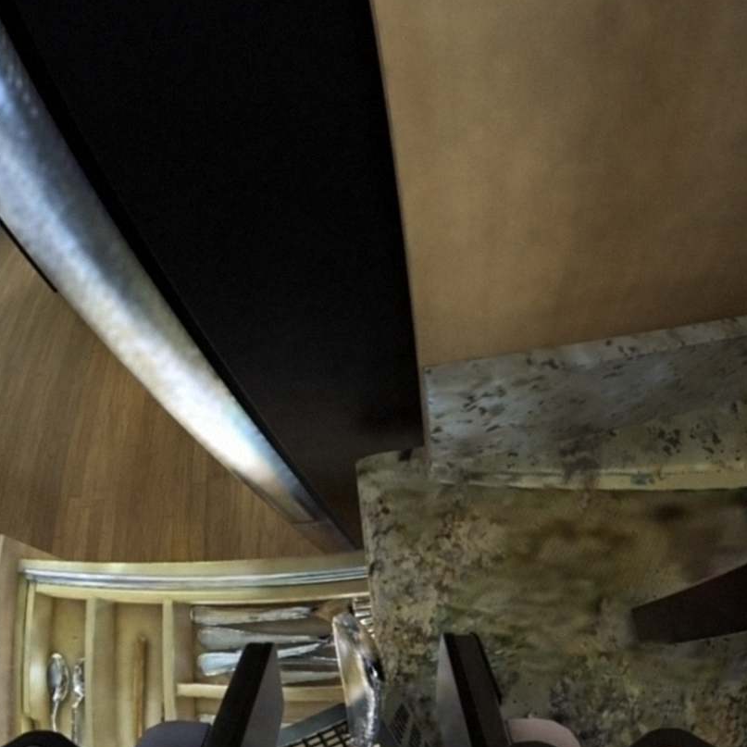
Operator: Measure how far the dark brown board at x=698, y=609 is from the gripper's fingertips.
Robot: approximately 18.2 centimeters
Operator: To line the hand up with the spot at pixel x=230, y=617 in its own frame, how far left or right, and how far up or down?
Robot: left by 12.3 centimeters / down by 17.3 centimeters
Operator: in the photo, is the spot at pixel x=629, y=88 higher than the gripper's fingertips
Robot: yep
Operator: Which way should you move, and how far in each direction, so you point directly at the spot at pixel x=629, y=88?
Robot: right by 9.1 centimeters / up by 16.3 centimeters
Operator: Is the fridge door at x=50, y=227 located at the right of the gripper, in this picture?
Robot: nope
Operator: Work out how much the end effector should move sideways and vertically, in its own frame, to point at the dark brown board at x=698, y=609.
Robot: right by 16.1 centimeters / down by 4.9 centimeters
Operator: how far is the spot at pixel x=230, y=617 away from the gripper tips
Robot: approximately 35.5 centimeters
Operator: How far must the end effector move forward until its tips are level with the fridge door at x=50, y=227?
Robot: approximately 8.3 centimeters
